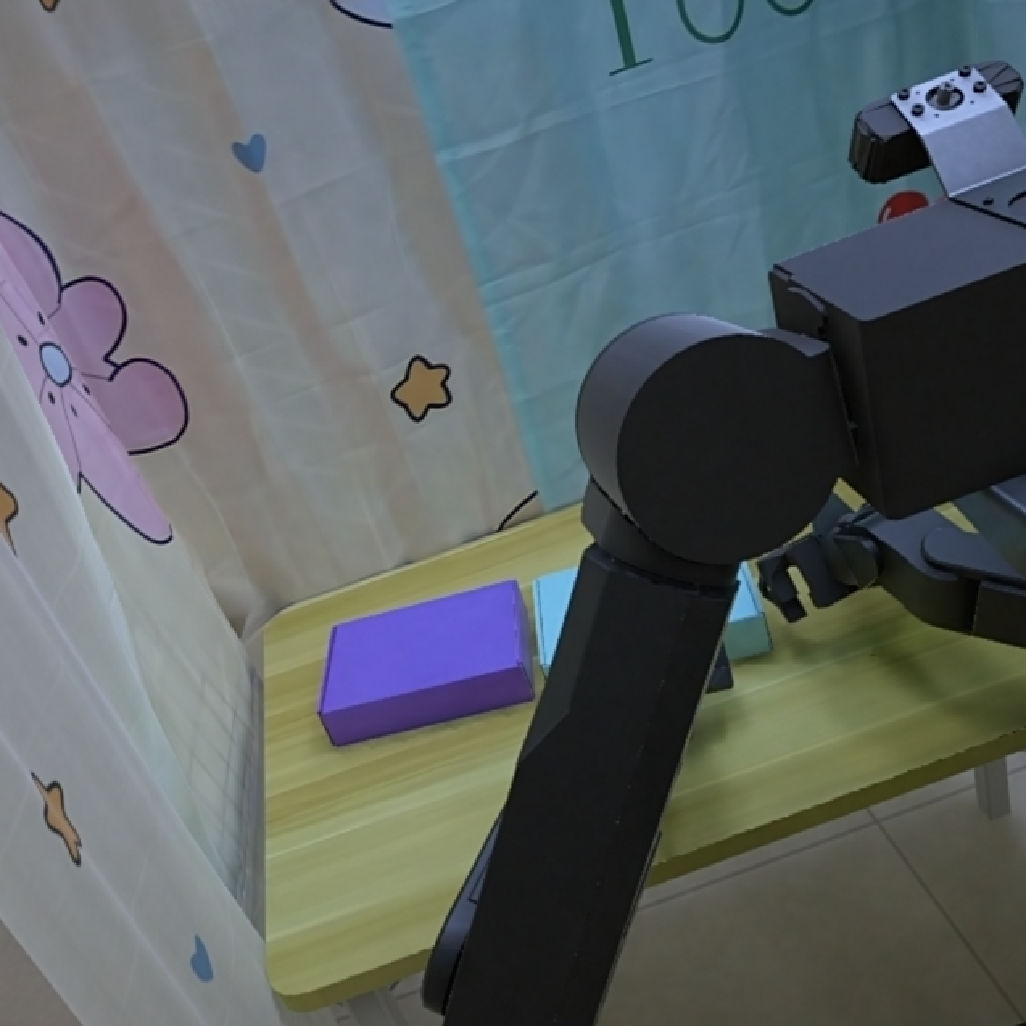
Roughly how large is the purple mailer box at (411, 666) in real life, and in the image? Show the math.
Real size ≈ 23.4 cm
Edges: (320, 688), (531, 638)
Size in pixels = √((531 - 320)² + (688 - 638)²) = 217 px
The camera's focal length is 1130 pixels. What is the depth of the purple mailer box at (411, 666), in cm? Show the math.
Depth = focal length · real size / size in pixels = 1130 · 23.4 / 217 = 121.9 cm
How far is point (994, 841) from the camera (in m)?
1.715
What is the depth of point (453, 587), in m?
1.396
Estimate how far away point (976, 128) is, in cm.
62.7
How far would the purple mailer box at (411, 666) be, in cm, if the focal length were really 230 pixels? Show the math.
Depth = focal length · real size / size in pixels = 230 · 23.4 / 217 = 24.8 cm
